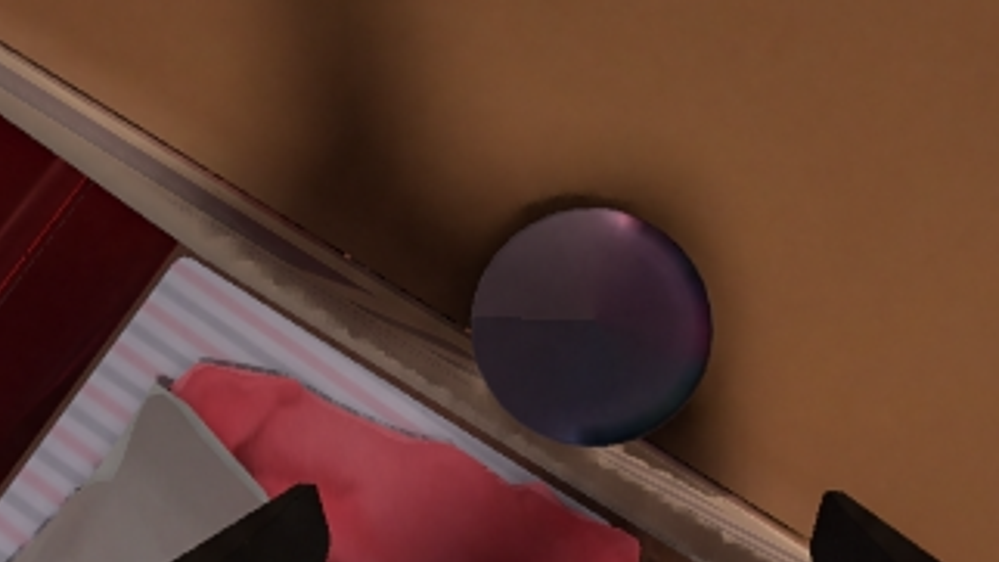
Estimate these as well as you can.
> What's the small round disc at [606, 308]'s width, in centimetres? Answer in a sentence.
Edge to edge, the small round disc at [606, 308] spans 5.4 centimetres.
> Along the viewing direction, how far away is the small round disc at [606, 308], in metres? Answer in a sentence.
From the viewpoint of this photo, the small round disc at [606, 308] is 0.146 metres away.
